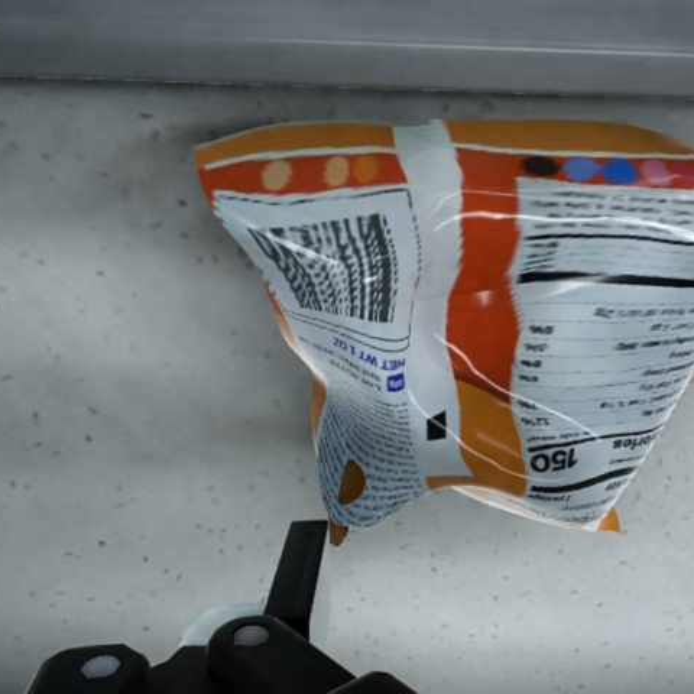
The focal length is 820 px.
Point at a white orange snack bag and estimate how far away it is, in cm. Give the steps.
Location: (489, 369)
Edge pixels: (478, 120), (478, 499)
Span in the image = 499 - 120 = 379 px
Actual span ~ 8.9 cm
Distance from the camera = focal length * actual span / span in the image = 820 * 8.9 / 379 = 19.3 cm
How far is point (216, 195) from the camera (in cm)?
17.8
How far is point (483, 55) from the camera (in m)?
0.175
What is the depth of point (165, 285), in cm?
22.5
